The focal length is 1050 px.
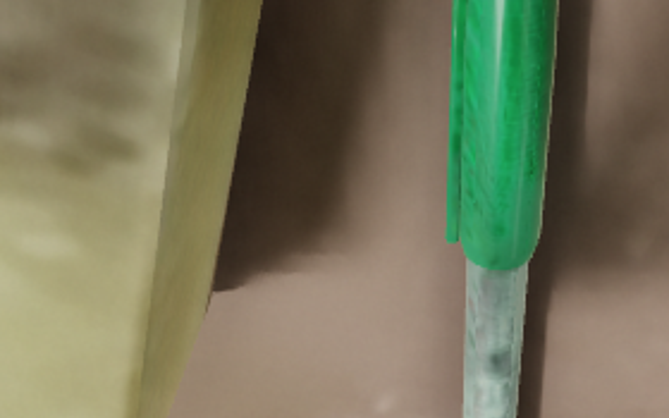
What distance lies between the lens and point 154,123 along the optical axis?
0.273ft

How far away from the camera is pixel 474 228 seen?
121 mm

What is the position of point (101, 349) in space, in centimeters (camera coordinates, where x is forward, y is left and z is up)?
(10.0, 2.1, -1.3)

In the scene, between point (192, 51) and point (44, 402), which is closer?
point (192, 51)

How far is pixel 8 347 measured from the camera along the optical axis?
0.102 meters

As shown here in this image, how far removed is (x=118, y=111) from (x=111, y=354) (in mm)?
27

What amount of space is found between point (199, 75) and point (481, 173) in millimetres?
40

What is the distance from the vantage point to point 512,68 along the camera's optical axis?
4.20 inches

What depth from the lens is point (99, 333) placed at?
0.098 m

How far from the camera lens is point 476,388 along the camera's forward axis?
138 millimetres

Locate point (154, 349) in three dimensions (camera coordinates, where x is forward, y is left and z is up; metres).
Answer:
(0.102, 0.017, -0.013)

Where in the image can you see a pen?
[488, 318]

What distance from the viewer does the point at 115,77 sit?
8.1 cm

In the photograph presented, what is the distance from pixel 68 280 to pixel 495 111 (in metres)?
0.046

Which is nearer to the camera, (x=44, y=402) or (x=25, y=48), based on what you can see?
(x=25, y=48)

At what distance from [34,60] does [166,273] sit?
2.4 centimetres

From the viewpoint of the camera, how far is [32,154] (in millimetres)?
87
